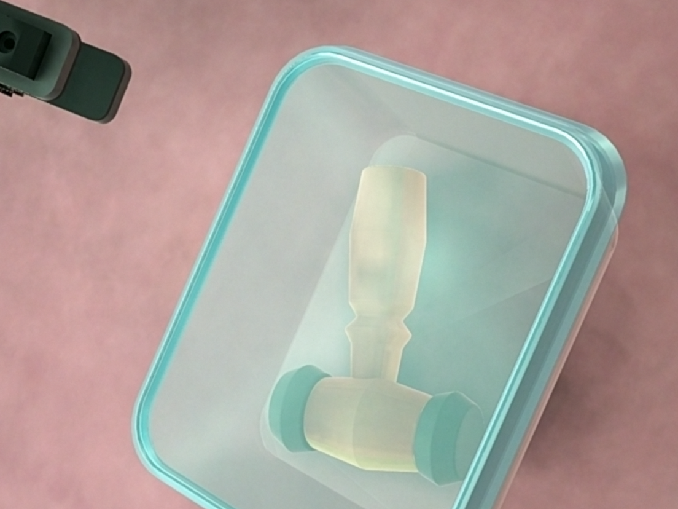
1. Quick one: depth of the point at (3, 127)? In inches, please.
18.9 inches
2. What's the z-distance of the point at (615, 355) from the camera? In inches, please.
13.3 inches
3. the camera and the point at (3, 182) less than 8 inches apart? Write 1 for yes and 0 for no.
0
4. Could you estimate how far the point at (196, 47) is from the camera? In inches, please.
17.2 inches
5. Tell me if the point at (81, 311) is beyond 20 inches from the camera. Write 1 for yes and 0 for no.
0
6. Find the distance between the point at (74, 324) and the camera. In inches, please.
17.3 inches
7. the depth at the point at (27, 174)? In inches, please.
18.4 inches
